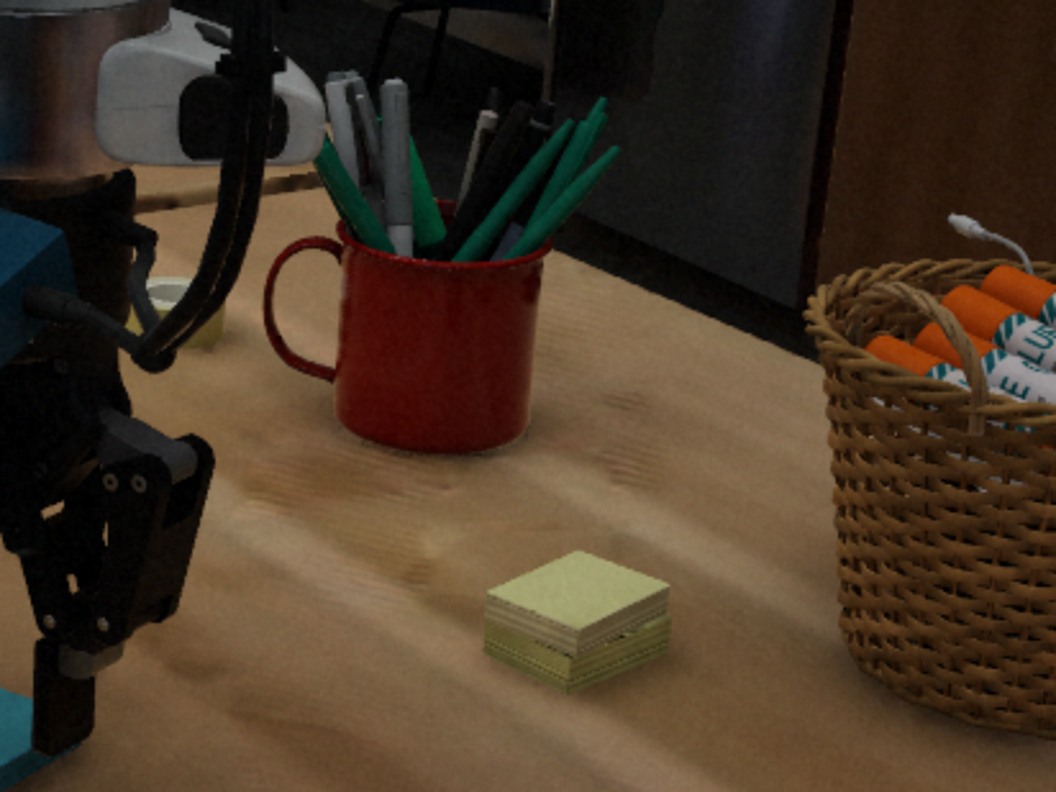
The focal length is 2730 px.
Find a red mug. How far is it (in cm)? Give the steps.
Position in the image: (388, 380)
Opposite edges: (264, 325), (535, 349)
Size in the image = √((535 - 264)² + (349 - 325)²) = 272 px
Physical size ≈ 11.1 cm
Depth = focal length × physical size / size in the image = 2730 × 11.1 / 272 = 111.4 cm
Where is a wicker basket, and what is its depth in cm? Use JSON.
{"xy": [870, 552], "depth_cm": 87.9}
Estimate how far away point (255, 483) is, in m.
1.038
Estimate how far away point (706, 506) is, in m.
1.040
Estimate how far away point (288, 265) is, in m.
1.293
